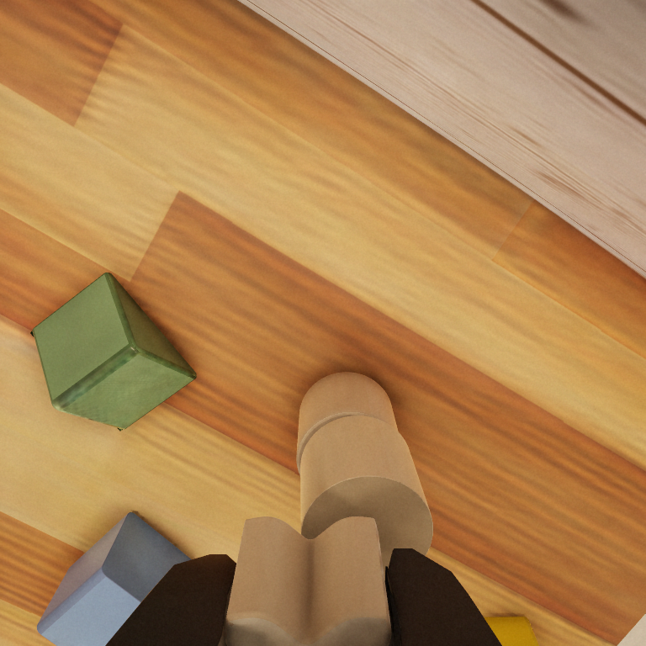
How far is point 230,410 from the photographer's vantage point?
196 mm

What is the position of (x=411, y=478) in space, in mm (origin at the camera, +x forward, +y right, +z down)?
(143, 20, 35)

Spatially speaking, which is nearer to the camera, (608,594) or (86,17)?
(86,17)

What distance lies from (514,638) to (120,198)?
0.604 feet

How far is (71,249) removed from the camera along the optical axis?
0.182 metres

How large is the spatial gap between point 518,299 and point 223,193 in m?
0.090

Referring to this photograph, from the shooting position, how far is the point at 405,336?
0.622ft

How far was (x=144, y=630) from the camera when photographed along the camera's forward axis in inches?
3.59

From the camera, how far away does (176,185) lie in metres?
0.176

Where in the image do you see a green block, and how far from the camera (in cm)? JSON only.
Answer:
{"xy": [104, 379], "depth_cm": 17.3}

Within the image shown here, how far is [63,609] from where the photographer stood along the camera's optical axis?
18.1cm

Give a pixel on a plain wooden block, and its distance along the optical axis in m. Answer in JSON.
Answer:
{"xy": [320, 412], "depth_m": 0.169}

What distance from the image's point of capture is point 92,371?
17.1 cm

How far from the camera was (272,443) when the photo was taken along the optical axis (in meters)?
0.200

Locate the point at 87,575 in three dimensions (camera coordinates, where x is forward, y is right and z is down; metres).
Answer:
(0.183, -0.067, 0.072)

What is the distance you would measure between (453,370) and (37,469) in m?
0.133

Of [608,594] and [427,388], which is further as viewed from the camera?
[608,594]

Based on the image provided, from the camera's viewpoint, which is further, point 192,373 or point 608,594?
point 608,594
